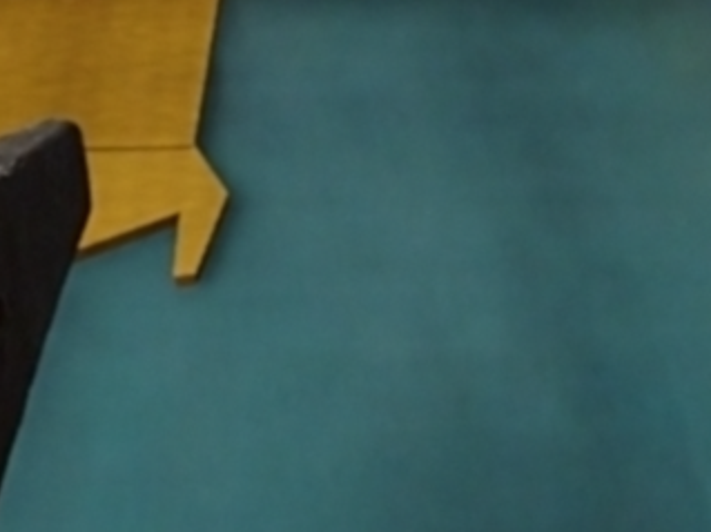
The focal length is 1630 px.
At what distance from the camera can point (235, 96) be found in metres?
0.28

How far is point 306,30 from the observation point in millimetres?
290

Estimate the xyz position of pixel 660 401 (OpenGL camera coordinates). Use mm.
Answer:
(42, -19, -223)

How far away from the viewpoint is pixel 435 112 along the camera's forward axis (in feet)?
0.89

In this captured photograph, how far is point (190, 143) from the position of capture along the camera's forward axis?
26.2 centimetres

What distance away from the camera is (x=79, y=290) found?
0.792ft

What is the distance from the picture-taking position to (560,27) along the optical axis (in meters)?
0.29

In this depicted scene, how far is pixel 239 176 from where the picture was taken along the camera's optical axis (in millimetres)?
260

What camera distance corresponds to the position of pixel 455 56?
28.3 centimetres

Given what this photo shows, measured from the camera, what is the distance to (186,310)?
0.781 ft
